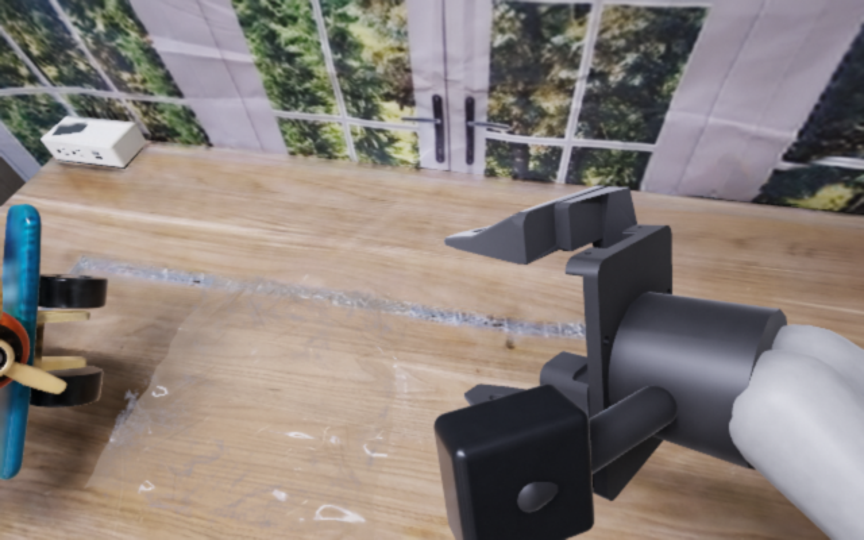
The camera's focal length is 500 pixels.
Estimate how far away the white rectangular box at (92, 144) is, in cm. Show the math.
True size: about 8.1 cm
Opposite edges: (91, 164), (95, 119)
Size in the image = sqrt((95 - 91)^2 + (164 - 119)^2) = 45 px
Distance from the camera = focal length * true size / size in the image = 500 * 8.1 / 45 = 90.0 cm
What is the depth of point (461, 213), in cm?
74.3
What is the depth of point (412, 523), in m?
0.491
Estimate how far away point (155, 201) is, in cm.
79.6
